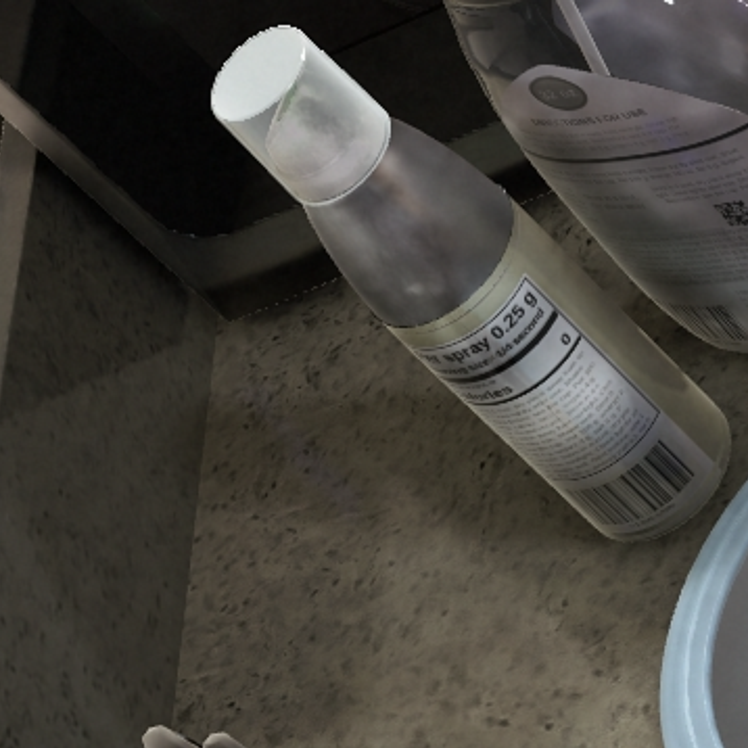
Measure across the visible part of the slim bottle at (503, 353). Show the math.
Physical span ≈ 5.3 cm
Edge pixels: (460, 398), (584, 271)
Span in pixels = √((584 − 460)² + (398 − 271)²) = 177 px
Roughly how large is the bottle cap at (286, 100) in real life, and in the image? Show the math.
Physical span ≈ 5.2 cm
Edge pixels: (236, 50), (365, 179)
Span in pixels = √((365 − 236)² + (179 − 50)²) = 182 px
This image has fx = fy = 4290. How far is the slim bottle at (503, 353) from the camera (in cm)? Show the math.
Distance = focal length × physical span / span in pixels = 4290 × 5.3 / 177 = 128.5 cm
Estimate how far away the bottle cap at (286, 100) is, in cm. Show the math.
Distance = focal length × physical span / span in pixels = 4290 × 5.2 / 182 = 122.6 cm
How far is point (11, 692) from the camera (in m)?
1.336
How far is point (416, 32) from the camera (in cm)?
136.3
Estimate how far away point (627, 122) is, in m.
1.244
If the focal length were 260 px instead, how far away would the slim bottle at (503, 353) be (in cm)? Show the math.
Distance = focal length × physical span / span in pixels = 260 × 5.3 / 177 = 7.8 cm
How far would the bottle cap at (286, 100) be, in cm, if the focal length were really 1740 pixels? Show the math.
Distance = focal length × physical span / span in pixels = 1740 × 5.2 / 182 = 49.7 cm
